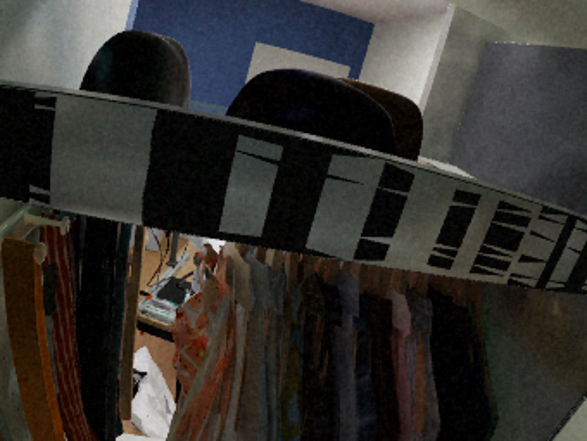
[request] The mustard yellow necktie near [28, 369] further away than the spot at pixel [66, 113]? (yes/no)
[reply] yes
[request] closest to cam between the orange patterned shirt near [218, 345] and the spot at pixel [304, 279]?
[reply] the orange patterned shirt near [218, 345]
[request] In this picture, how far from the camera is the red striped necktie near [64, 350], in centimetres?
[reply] 41.8 centimeters
